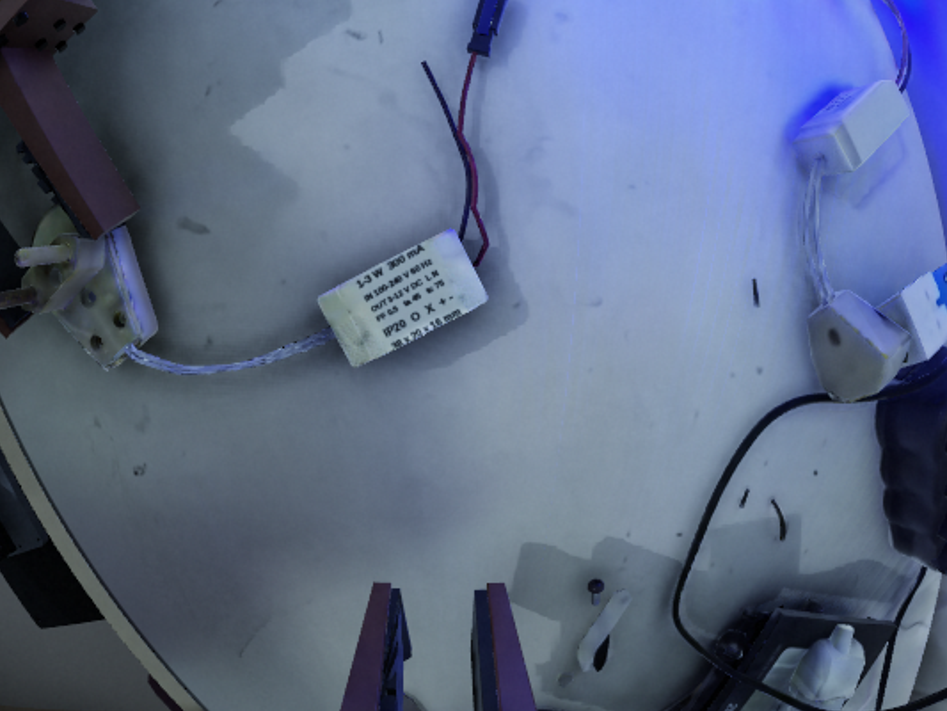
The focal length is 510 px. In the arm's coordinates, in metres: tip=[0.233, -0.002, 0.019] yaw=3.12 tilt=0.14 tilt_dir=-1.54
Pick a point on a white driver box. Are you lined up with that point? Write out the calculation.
White driver box: at (363, 306)
Spot straight below the gripper: (440, 531)
Offset right in the image ≈ -0.019 m
Offset up in the image ≈ 0.075 m
Image right, in the arm's axes = (cos(yaw), sin(yaw)) = (cos(3.12), sin(3.12)) = (-1.000, 0.022)
Image up, in the arm's axes = (-sin(yaw), cos(yaw)) = (-0.022, -1.000)
Move = offset right × image right + offset up × image up = -0.019 × (-1.000, 0.022) + 0.075 × (-0.022, -1.000) = (0.017, -0.075) m
Goal = tip + move = (0.233, -0.002) + (0.017, -0.075) = (0.250, -0.077) m
Distance to move = √(0.017² + (-0.075)²) = 0.077 m
Lined up (within 0.02 m)? 0.077 ≥ 0.02, so no
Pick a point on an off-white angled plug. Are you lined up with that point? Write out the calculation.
Off-white angled plug: at (851, 361)
Spot straight below the gripper: (440, 531)
Offset right in the image ≈ 0.127 m
Offset up in the image ≈ 0.062 m
Image right, in the arm's axes = (cos(yaw), sin(yaw)) = (cos(3.12), sin(3.12)) = (-1.000, 0.022)
Image up, in the arm's axes = (-sin(yaw), cos(yaw)) = (-0.022, -1.000)
Move = offset right × image right + offset up × image up = 0.127 × (-1.000, 0.022) + 0.062 × (-0.022, -1.000) = (-0.128, -0.059) m
Goal = tip + move = (0.233, -0.002) + (-0.128, -0.059) = (0.105, -0.061) m
Distance to move = √((-0.128)² + (-0.059)²) = 0.141 m
Lined up (within 0.02 m)? 0.141 ≥ 0.02, so no
